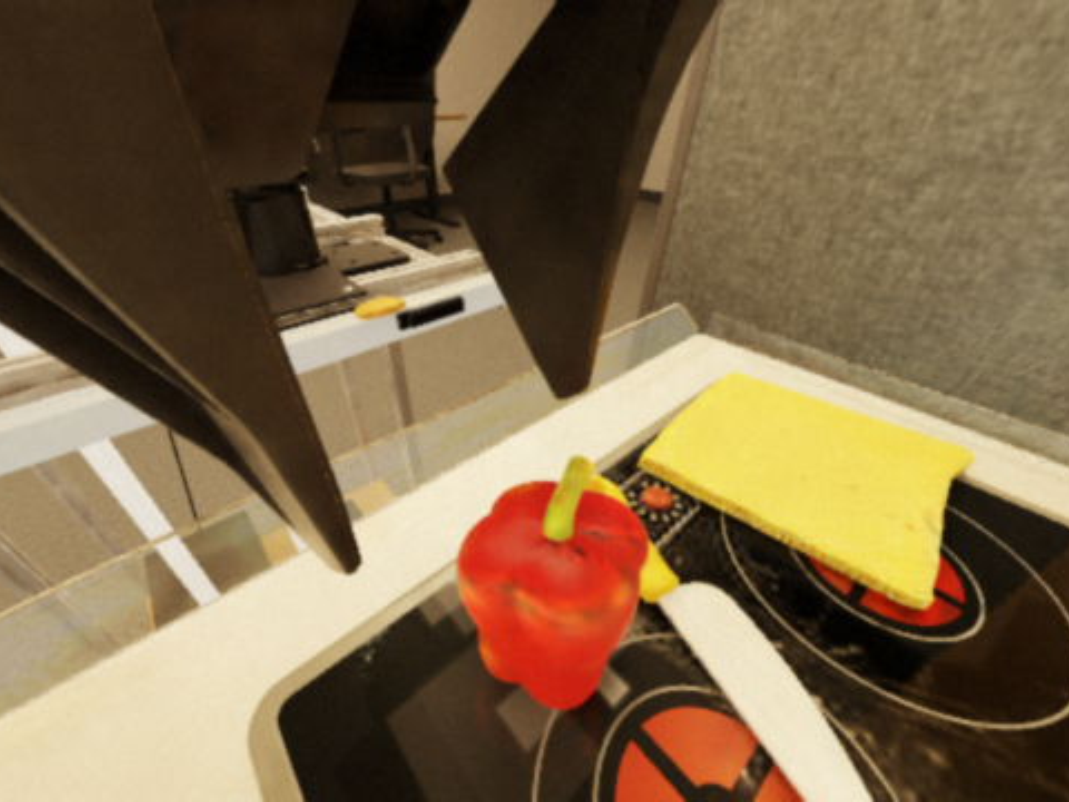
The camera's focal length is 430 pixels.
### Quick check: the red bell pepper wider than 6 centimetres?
No.

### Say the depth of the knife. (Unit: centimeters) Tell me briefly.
Depth: 11.1 centimetres.

